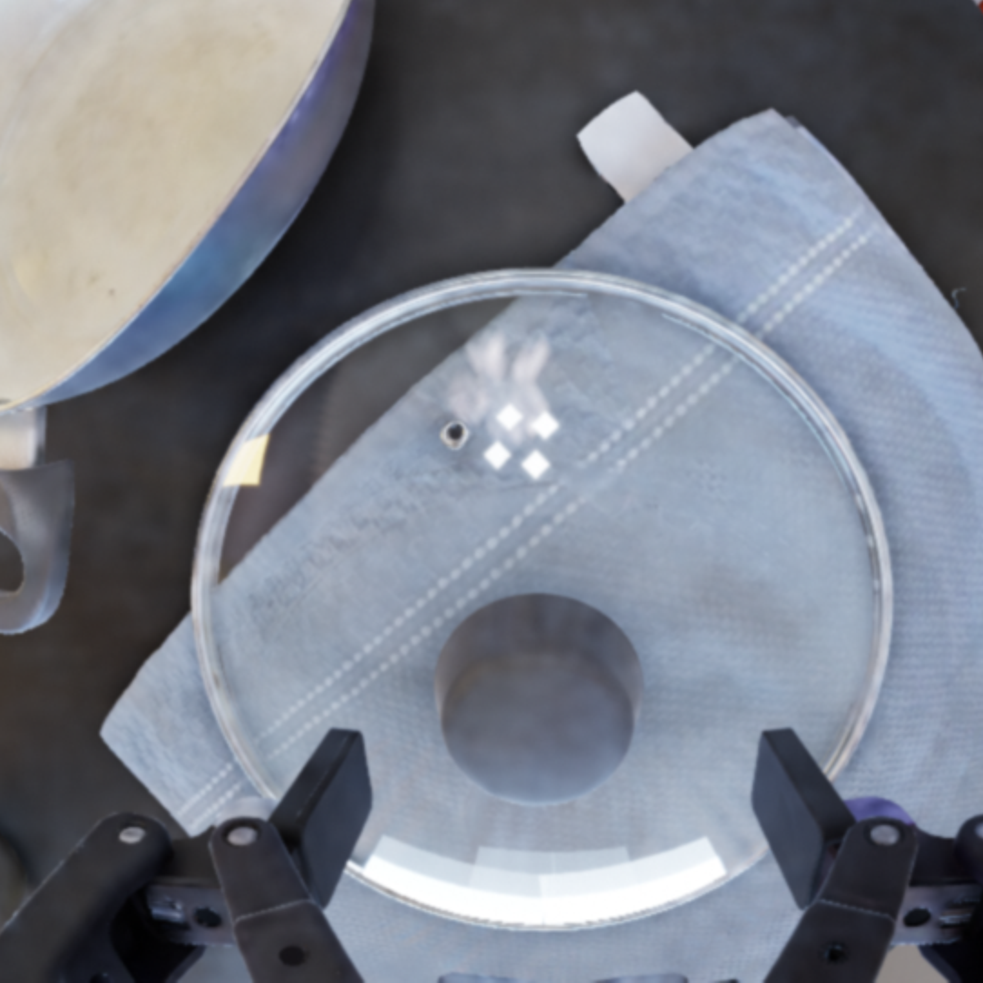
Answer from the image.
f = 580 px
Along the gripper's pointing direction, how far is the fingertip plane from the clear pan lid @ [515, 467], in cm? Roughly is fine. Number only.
5
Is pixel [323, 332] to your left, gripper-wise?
yes
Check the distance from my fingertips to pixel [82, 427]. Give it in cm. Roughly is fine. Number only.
23
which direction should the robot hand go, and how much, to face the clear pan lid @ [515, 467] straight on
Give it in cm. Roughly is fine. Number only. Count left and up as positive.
[1, 6]
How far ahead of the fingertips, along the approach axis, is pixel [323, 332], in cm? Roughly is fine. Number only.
8
